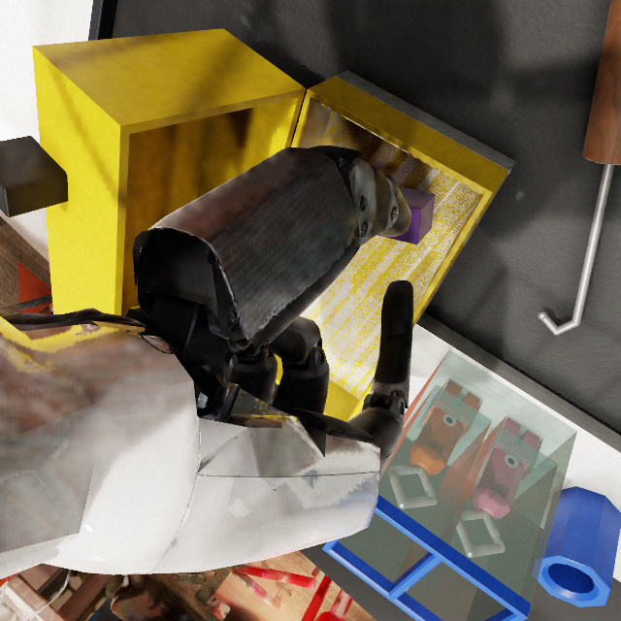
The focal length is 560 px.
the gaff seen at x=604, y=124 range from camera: 6.5 inches
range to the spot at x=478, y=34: 7.3 inches
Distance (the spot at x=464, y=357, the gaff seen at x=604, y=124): 4.3 inches
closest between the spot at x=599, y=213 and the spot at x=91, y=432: the spot at x=91, y=432
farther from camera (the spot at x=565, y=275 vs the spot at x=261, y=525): the spot at x=565, y=275
